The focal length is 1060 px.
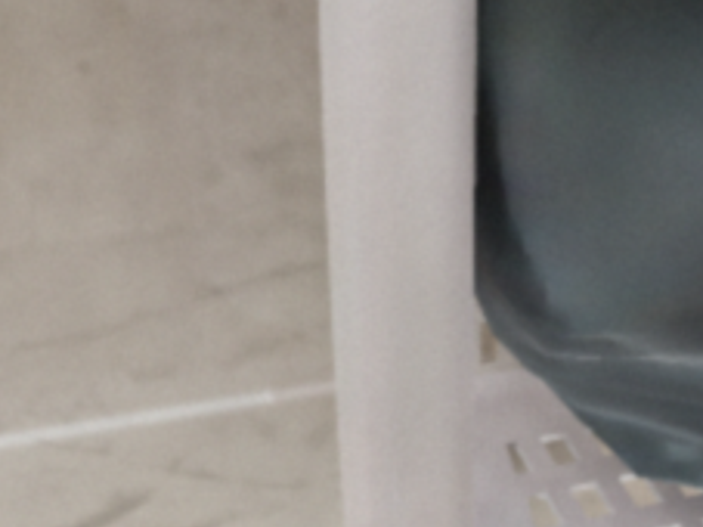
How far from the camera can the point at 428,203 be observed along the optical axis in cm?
9.6

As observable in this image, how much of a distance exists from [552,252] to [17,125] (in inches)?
4.59

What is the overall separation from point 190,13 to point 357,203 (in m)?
0.104

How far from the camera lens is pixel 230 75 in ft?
0.639

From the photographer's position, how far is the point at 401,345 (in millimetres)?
101

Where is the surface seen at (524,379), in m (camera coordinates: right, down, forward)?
(0.039, 0.026, 0.234)

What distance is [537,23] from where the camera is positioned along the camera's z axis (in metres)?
0.090

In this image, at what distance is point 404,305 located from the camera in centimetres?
10.0

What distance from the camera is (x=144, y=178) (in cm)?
19.7

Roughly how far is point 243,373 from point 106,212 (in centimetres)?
4.4

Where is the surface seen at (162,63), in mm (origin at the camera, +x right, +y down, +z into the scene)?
(-33, -36, 190)

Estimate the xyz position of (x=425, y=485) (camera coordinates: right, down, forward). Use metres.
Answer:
(0.008, 0.022, 0.108)

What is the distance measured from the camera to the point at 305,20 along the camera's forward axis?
0.640 feet

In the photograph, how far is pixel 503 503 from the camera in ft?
0.684

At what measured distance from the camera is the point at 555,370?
0.507 feet
